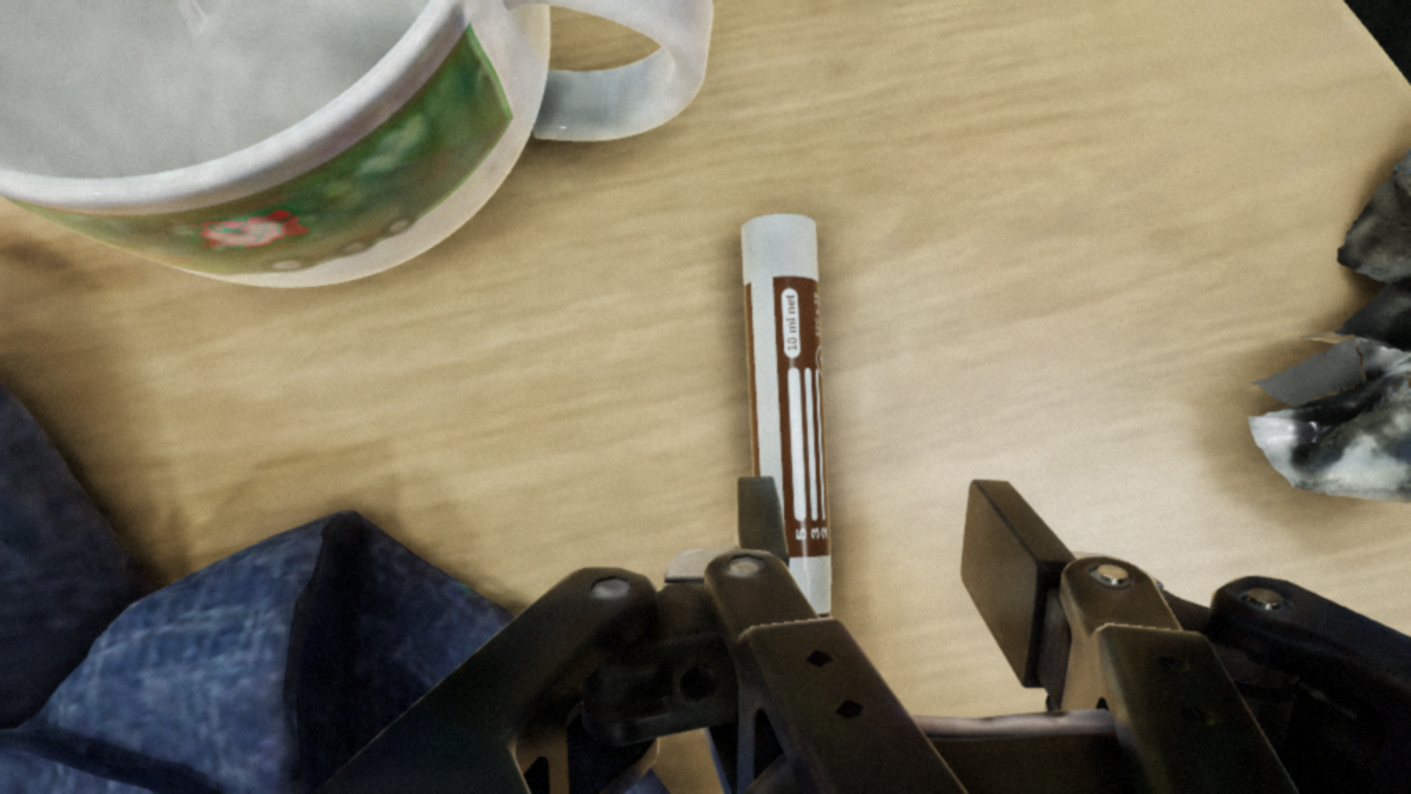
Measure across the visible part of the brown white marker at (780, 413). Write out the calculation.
Actual span ~ 1.7 cm
Edge pixels: (749, 415), (823, 412)
Span in pixels = sqrt((823 - 749)**2 + (415 - 412)**2) = 74 px
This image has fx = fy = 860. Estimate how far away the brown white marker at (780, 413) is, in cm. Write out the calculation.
Depth = focal length * actual span / span in pixels = 860 * 1.7 / 74 = 19.8 cm
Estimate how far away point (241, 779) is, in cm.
16.7
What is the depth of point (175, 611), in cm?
17.2
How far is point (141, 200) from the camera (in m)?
0.128
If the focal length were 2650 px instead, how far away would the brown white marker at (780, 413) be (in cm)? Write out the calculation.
Depth = focal length * actual span / span in pixels = 2650 * 1.7 / 74 = 60.9 cm
